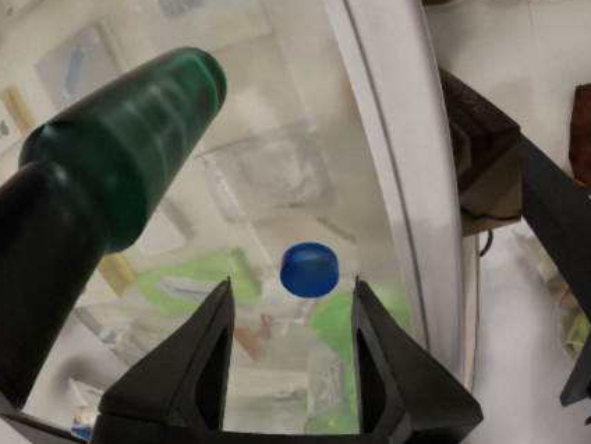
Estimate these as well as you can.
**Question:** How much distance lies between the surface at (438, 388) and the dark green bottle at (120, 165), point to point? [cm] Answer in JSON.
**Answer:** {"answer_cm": 8.4}

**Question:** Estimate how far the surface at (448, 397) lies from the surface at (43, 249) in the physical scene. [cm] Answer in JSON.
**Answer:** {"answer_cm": 8.6}

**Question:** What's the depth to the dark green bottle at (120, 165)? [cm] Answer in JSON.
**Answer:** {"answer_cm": 5.3}

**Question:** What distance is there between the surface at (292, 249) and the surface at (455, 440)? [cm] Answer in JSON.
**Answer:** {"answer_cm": 10.2}

